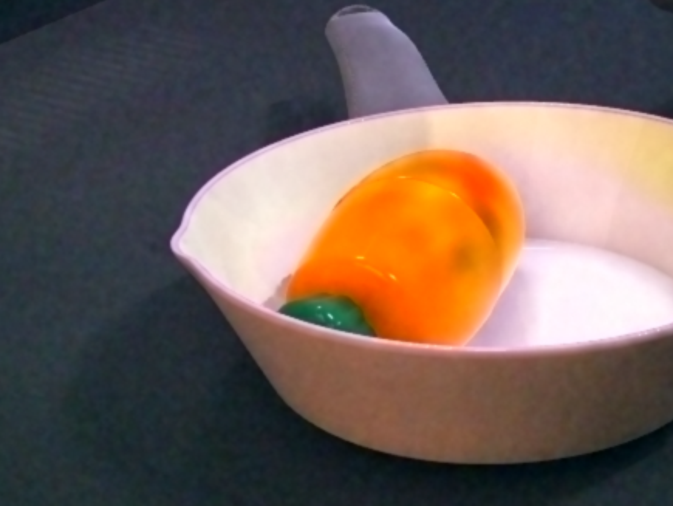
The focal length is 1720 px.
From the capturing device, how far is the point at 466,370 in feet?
0.930

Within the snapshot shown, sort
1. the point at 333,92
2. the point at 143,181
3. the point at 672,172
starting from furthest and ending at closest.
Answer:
the point at 333,92 > the point at 143,181 > the point at 672,172

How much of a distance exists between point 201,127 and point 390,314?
165 mm

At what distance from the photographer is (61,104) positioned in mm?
488

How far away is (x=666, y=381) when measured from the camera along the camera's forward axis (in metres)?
0.298

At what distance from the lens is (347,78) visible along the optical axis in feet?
1.364

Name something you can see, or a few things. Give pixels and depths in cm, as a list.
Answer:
- toy frying pan (563, 359): 28.1 cm
- toy carrot (488, 181): 34.9 cm

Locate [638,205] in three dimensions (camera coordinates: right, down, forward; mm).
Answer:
(65, -10, 370)

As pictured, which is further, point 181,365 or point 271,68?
point 271,68

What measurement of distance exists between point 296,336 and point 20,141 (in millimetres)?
195

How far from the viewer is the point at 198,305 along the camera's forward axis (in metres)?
0.380

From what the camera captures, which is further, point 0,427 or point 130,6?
point 130,6

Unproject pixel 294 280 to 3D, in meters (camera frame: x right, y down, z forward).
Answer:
(-0.008, 0.005, 0.326)

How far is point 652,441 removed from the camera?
32.5cm

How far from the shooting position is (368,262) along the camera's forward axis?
1.041 ft

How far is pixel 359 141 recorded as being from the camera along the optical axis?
1.245ft

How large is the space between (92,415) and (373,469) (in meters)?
0.060

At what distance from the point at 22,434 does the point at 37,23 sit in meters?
0.244
